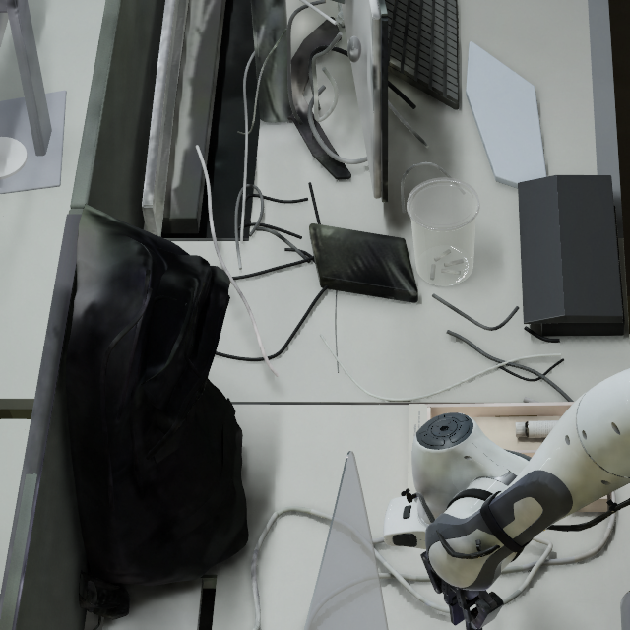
Between the clear divider panel at (x=345, y=552) and pixel (x=12, y=491), the one closer to the camera is the clear divider panel at (x=345, y=552).
Of the two, pixel (x=393, y=504) and the monitor at (x=361, y=29), the one nearest the camera is pixel (x=393, y=504).
Weighing the pale angular slab at (x=488, y=94) against the black backpack at (x=154, y=490) for camera distance, the nearer is the black backpack.
Along the camera's viewing axis, the dark grey angular box at (x=564, y=260) is 11.3 ft out.
